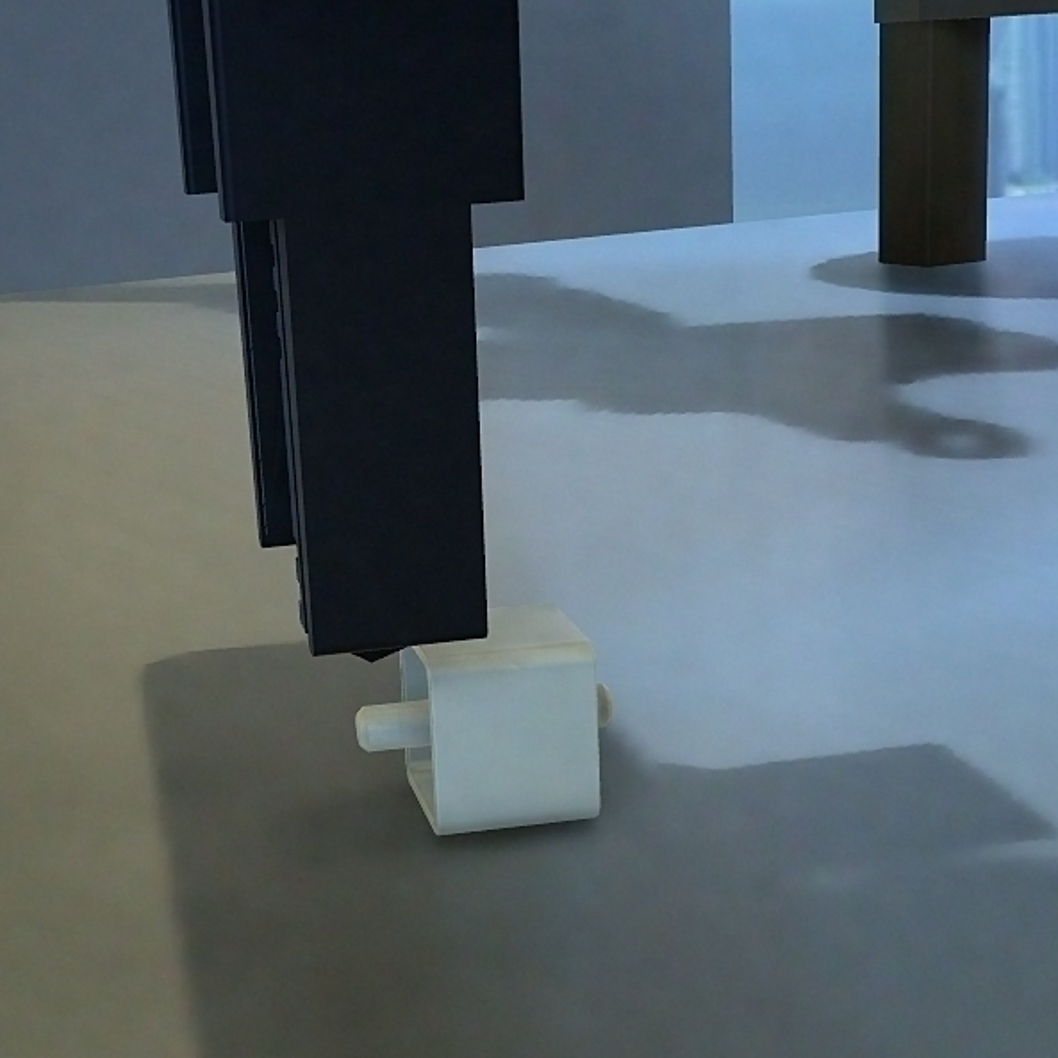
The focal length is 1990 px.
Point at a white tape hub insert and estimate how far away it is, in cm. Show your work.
Location: (536, 744)
Edges: (357, 734), (611, 705)
Span in the image = √((611 − 357)² + (734 − 705)²) = 256 px
Actual span ≈ 2.6 cm
Distance from the camera = focal length × actual span ÷ span in the image = 1990 × 2.6 ÷ 256 = 20.2 cm
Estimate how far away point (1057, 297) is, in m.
0.582
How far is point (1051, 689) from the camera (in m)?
0.231
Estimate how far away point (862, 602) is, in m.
0.272
